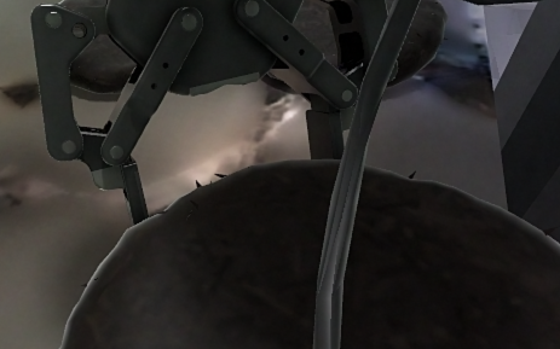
[request] Okay, the point at x=105, y=36 versus the point at x=336, y=266: which one's closer to the camera?
[reply] The point at x=336, y=266.
[request] Need depth of the point at x=212, y=277 from the camera.
[reply] Approx. 17.4cm.
[request] What's the distance from my viewpoint to the point at x=143, y=275?
[reply] Approx. 17.2cm.
[request] how far apart the point at x=212, y=277 and the point at x=336, y=266
[reply] Approx. 7.2cm.
[request] Let me know the depth of the point at x=553, y=318.
[reply] Approx. 18.3cm.
